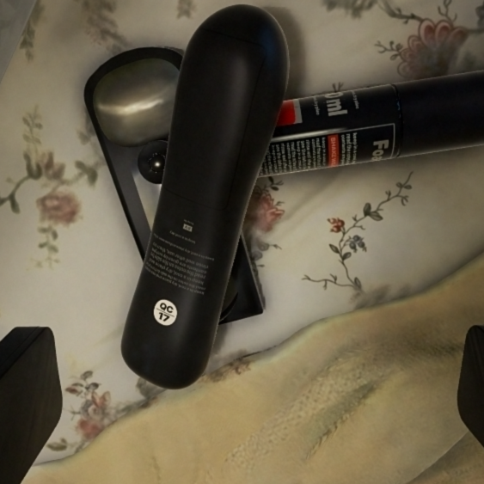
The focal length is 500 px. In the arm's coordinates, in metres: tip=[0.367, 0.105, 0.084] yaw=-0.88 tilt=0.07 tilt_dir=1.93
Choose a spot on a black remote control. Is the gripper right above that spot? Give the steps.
Black remote control: at (197, 219)
Where the gripper would land: (268, 217)
Gap right in the picture ≈ -0.033 m
Gap up in the picture ≈ 0.008 m
Picture right, in the arm's axes = (cos(yaw), sin(yaw)) = (cos(-0.88), sin(-0.88)) = (0.637, -0.771)
Picture up, in the arm's axes = (-sin(yaw), cos(yaw)) = (0.771, 0.637)
Move = gap right · picture right + gap up · picture up = -0.033 · (0.637, -0.771) + 0.008 · (0.771, 0.637) = (-0.015, 0.031) m
Target = tip + move = (0.367, 0.105) + (-0.015, 0.031) = (0.352, 0.136) m
Distance to move = √((-0.015)² + 0.031²) = 0.034 m
Lined up (within 0.02 m)? 0.034 ≥ 0.02, so no
